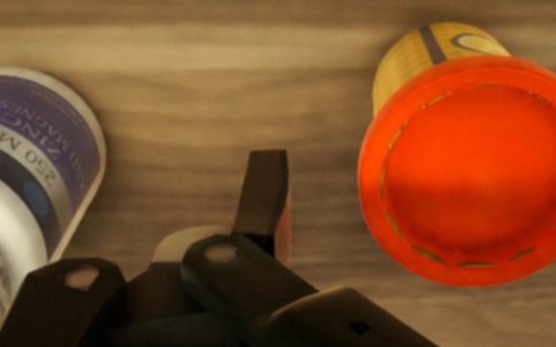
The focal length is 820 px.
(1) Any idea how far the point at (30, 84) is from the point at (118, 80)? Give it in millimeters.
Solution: around 23 mm
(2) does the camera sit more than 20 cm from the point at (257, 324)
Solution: no
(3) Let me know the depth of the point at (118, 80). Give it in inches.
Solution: around 8.6 in
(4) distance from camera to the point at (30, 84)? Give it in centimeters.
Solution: around 20.8 cm
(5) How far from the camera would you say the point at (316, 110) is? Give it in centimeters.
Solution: around 22.0 cm
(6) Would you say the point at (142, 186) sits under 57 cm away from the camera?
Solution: yes
